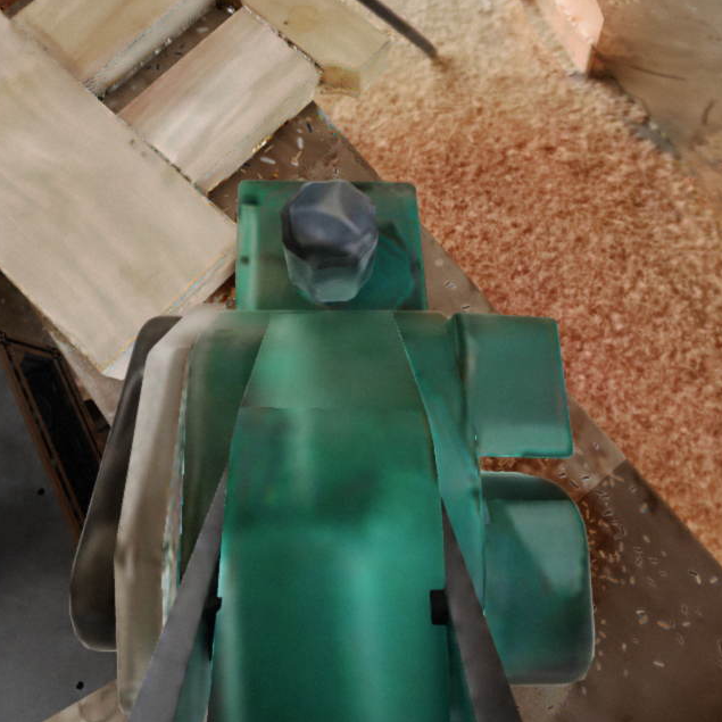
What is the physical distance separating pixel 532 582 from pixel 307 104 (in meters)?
0.38

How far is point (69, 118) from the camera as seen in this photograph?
32.0 centimetres

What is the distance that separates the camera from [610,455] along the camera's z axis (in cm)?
33.0

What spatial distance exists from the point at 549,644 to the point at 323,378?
111mm

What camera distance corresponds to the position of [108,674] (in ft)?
1.68

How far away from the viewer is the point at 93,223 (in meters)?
0.31

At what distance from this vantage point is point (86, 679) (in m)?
0.51

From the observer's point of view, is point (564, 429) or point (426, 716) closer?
point (426, 716)

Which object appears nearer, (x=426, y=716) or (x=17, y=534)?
(x=426, y=716)

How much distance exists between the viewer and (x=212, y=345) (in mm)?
153

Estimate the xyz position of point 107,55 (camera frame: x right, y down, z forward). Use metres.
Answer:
(-0.208, -0.251, 0.334)

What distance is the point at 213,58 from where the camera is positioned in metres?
0.34

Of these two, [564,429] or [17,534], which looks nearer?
[564,429]

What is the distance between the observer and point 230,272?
1.082 ft

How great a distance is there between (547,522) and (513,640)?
3.8cm

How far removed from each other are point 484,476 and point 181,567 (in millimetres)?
113

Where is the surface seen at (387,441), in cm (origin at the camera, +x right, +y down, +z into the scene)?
(0.6, 1.8, 9.8)

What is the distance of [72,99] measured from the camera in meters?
0.32

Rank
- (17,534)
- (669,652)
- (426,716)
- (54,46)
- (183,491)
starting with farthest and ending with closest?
1. (17,534)
2. (54,46)
3. (669,652)
4. (183,491)
5. (426,716)

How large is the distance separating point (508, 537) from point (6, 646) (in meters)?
0.69

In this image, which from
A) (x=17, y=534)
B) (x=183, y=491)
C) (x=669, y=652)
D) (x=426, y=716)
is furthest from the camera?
(x=17, y=534)

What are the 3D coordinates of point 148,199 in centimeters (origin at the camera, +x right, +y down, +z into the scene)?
(-16.2, -12.3, 31.2)

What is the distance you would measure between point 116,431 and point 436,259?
10.58 inches
